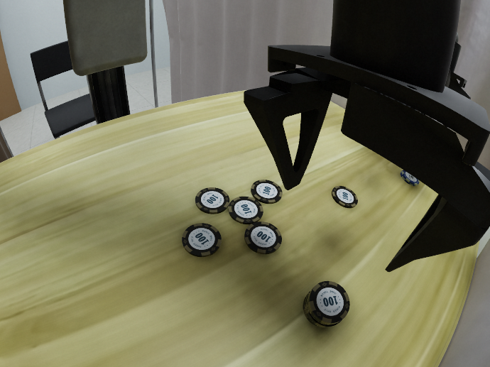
Ignore everything else; how wide is the black chip seen at [202, 240] in centimetres? Leave out the unit.
4.0
distance camera the black chip seen at [202, 240]
(in centimetres) Leave out the unit.
24.0
